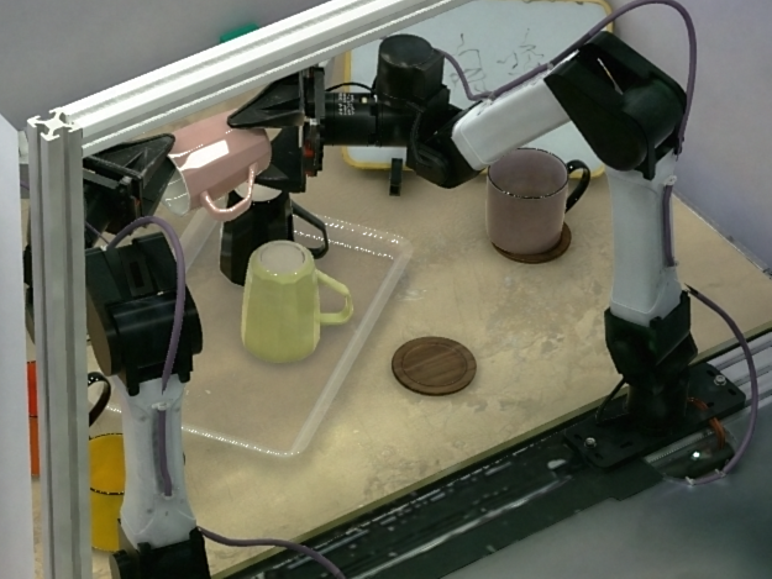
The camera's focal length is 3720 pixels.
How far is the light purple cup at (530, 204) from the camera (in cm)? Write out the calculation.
Real size ≈ 11.8 cm
Opposite edges: (517, 252), (545, 150)
Apparent size = √((545 − 517)² + (252 − 150)²) = 106 px
Distance = focal length × real size ÷ apparent size = 3720 × 11.8 ÷ 106 = 414.1 cm
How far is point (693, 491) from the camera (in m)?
3.826
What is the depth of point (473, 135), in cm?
380.9
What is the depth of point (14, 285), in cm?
283.3
